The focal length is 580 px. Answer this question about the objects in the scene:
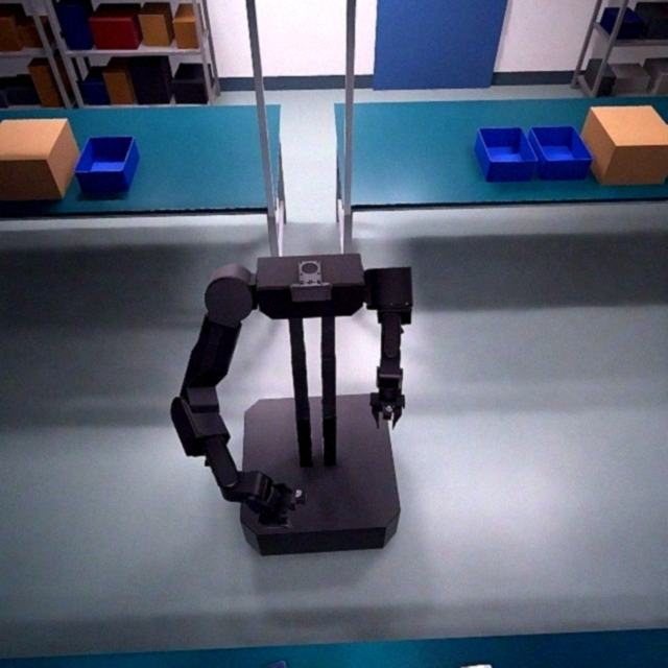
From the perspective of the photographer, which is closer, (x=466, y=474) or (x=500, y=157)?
(x=466, y=474)

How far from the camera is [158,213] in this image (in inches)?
103.25

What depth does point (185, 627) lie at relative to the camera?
84.61 inches

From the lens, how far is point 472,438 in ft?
8.787

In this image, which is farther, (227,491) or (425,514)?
(425,514)

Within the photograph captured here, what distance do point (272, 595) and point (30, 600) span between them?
923 mm

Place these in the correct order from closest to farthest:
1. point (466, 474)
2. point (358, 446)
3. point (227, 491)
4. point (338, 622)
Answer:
point (227, 491) → point (338, 622) → point (358, 446) → point (466, 474)

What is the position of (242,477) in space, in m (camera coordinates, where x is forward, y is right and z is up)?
(1.428, -0.225, -0.354)

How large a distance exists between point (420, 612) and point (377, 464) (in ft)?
1.843

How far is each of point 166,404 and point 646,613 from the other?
7.220 feet

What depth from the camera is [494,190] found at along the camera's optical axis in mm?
2705

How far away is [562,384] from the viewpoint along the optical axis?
113.47 inches

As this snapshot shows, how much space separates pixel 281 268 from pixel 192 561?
144.8 centimetres

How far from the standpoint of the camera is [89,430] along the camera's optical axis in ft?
8.893

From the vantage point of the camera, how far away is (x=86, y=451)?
2638mm

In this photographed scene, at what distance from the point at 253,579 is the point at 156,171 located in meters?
1.910

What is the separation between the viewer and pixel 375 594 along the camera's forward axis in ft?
7.304

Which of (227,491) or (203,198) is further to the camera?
(203,198)

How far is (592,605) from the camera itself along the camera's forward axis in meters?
2.198

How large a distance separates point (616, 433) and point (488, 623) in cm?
110.0

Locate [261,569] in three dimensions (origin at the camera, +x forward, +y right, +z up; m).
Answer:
(2.289, -0.286, -0.929)

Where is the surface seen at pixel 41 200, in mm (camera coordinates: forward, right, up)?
(2656, -1341, 610)

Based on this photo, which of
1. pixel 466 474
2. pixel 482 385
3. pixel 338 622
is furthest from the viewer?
pixel 482 385
